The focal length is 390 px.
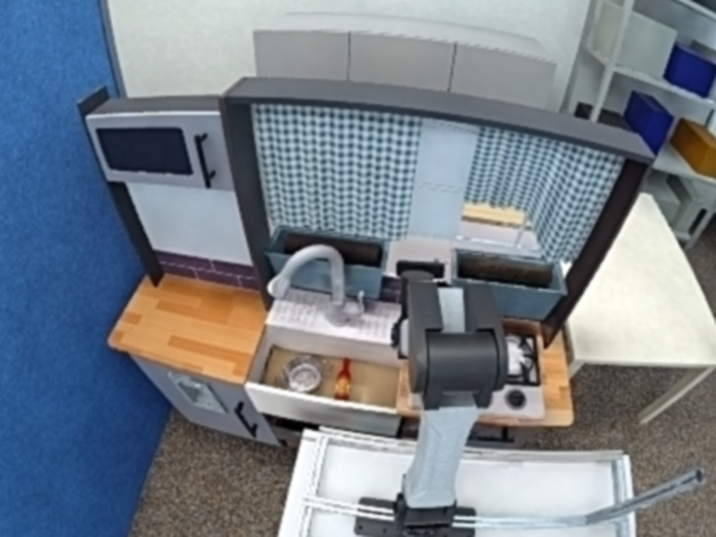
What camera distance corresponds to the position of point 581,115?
163.7cm

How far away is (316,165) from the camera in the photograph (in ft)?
2.193

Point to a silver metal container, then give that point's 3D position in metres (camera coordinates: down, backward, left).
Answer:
(311, 371), at (0.247, -0.905, 0.112)

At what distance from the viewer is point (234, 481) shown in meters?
1.087

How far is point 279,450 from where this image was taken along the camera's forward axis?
1169 mm

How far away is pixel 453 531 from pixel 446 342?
1.353 feet

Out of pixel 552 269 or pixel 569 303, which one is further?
pixel 552 269

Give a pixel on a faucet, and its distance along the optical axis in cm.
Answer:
[275,288], 73.2 cm

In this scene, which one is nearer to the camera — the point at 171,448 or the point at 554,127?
the point at 554,127

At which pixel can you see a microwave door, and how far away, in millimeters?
(149, 137), 599 millimeters

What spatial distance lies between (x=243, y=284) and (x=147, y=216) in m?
0.288

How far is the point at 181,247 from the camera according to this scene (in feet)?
2.868

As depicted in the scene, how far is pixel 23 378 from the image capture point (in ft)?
1.882

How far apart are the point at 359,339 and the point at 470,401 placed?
1.640ft

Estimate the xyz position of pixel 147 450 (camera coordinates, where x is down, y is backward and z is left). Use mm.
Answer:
(591, -1049, 691)

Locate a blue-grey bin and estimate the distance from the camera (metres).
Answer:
[530, 305], 0.794 metres

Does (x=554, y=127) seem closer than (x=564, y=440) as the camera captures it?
Yes

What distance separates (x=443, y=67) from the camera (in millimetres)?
1415

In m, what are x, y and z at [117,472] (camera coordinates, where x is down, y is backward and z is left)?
(0.594, -0.880, 0.711)

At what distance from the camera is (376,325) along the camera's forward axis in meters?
0.880

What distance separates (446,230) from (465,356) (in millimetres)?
422
